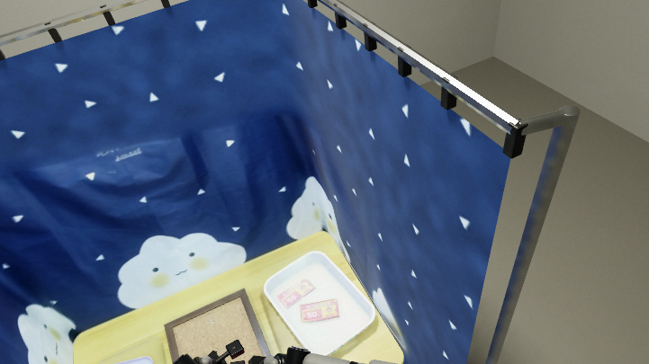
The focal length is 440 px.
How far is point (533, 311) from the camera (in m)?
2.142
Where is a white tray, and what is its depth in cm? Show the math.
Position in the image: (316, 337)
Edges: (287, 325), (349, 279)
Size in pixels = √((349 − 287)² + (325 − 279)²) = 77 px
Real size ≈ 25.7 cm
Depth = focal length × real size / size in pixels = 440 × 25.7 / 77 = 146.9 cm
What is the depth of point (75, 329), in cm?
155.1
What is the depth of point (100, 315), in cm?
158.1
